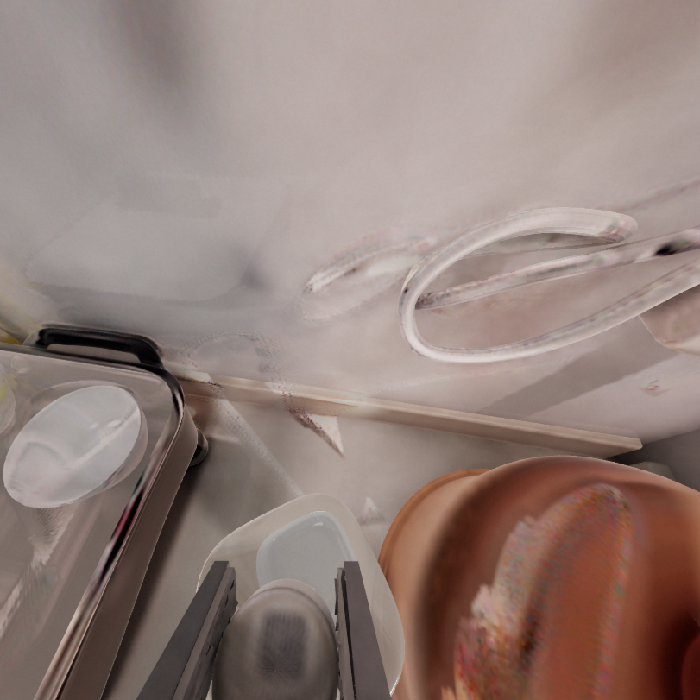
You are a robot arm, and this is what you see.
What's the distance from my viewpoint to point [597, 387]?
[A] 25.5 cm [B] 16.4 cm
[A] 25.5 cm
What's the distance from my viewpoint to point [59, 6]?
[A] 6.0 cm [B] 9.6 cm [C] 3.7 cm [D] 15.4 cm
[B] 9.6 cm
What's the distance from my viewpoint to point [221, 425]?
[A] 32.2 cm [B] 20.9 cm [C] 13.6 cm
[A] 32.2 cm
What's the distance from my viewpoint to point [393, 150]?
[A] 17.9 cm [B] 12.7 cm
[B] 12.7 cm
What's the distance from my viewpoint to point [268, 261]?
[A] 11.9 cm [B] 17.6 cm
[B] 17.6 cm
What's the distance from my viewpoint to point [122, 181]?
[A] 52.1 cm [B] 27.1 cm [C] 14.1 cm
[C] 14.1 cm
